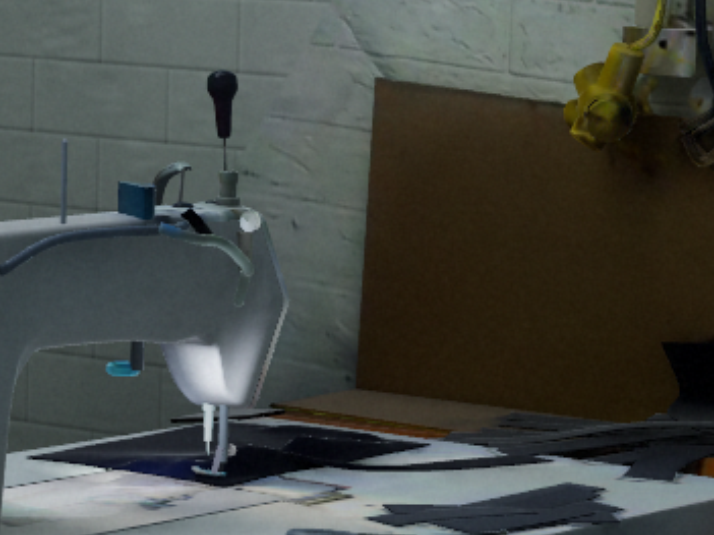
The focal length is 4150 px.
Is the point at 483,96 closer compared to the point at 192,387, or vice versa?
the point at 192,387

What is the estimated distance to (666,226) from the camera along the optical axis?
3620 millimetres

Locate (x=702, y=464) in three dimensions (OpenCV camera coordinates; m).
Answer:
(0.281, 0.160, 3.374)

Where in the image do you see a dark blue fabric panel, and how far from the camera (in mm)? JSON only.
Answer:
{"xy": [153, 454], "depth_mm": 3329}

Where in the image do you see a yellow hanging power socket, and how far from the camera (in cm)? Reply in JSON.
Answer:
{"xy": [605, 114], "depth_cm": 356.9}

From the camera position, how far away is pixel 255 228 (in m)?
3.154

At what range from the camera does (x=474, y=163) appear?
3737 mm

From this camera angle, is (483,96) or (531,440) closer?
(531,440)

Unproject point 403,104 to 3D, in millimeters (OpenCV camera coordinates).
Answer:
(43, -148, 3780)

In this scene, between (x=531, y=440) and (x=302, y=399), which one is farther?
(x=302, y=399)

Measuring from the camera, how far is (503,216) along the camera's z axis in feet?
12.207

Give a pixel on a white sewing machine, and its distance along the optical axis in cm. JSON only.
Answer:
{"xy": [147, 275], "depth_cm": 309.1}

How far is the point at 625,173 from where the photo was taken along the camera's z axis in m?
3.643

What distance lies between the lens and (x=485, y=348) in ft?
12.263

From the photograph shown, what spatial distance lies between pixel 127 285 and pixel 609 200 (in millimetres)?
705

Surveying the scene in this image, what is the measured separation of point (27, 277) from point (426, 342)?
0.856m

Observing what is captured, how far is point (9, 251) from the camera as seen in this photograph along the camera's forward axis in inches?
116.50

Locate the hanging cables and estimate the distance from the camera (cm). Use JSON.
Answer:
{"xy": [692, 149], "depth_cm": 357.0}

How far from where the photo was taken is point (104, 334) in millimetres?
3064

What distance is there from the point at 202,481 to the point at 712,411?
536 millimetres

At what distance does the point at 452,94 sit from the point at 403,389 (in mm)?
275
